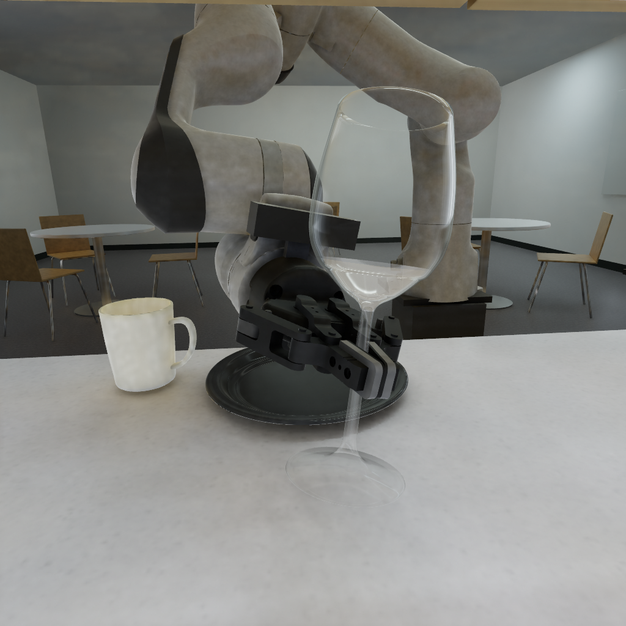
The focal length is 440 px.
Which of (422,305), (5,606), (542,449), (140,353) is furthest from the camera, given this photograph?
(422,305)

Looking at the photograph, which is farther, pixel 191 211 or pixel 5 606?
pixel 191 211

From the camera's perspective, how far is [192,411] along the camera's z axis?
1.433 feet

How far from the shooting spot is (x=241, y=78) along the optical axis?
520mm

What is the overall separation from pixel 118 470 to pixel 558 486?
1.100ft

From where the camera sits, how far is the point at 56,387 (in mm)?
495

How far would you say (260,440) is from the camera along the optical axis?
0.384 m

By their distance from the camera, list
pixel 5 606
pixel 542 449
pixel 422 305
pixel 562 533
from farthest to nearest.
1. pixel 422 305
2. pixel 542 449
3. pixel 562 533
4. pixel 5 606

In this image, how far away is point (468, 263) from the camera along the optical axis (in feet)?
2.676

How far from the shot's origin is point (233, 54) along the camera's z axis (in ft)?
1.627

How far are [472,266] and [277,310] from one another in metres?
0.619

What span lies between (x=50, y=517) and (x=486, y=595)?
0.281 metres

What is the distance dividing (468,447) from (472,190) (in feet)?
1.815

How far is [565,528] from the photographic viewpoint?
281mm

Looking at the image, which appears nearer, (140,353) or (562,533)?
(562,533)

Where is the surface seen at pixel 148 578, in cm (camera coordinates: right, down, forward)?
(-9.5, 15.2, 25.0)

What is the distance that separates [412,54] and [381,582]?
0.733 meters

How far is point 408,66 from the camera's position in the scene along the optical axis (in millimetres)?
698

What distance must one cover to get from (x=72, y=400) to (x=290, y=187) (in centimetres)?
31.9

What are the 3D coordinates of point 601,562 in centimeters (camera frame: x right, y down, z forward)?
(16.9, 14.6, 25.5)

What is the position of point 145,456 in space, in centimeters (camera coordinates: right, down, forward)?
(-14.0, 12.0, 36.3)

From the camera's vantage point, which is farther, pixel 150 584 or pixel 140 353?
pixel 140 353

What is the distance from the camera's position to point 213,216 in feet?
1.335
